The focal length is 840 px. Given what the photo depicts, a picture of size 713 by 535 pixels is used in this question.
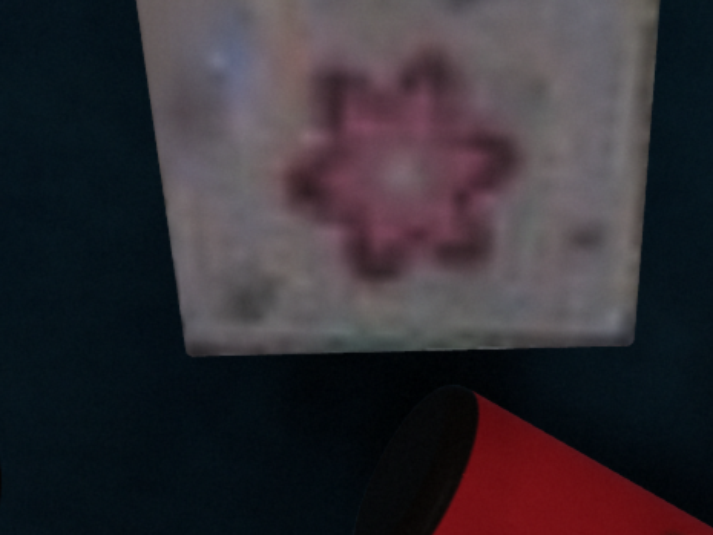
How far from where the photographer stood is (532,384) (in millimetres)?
213

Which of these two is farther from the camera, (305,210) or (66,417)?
(66,417)

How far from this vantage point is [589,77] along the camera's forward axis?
3.78 inches

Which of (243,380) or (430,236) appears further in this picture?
(243,380)

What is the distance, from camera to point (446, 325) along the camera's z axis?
0.357 feet

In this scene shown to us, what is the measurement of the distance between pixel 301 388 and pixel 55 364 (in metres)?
0.063

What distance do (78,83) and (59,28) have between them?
0.012 meters

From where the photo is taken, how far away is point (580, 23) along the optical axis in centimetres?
9.4

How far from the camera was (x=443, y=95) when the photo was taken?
0.322 ft

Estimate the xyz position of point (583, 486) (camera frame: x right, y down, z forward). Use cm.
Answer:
(5.1, 4.9, 18.5)

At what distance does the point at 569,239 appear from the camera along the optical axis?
10.3 cm

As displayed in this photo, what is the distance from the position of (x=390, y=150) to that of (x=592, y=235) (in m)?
0.027

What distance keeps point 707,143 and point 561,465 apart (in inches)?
3.15

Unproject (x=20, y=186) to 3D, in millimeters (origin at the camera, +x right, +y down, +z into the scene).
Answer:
(-79, -19, 203)

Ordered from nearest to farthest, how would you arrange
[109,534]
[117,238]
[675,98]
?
[675,98] < [117,238] < [109,534]

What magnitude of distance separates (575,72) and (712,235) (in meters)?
0.116

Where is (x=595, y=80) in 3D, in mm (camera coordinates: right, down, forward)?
(28, -22, 96)

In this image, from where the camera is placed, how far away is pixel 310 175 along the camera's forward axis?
0.337 ft

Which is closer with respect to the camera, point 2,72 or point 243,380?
point 2,72

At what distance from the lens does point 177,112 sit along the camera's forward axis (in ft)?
0.332

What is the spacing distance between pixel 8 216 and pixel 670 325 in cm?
16.3

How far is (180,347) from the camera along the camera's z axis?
21.6 centimetres

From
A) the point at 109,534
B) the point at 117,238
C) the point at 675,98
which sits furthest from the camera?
the point at 109,534
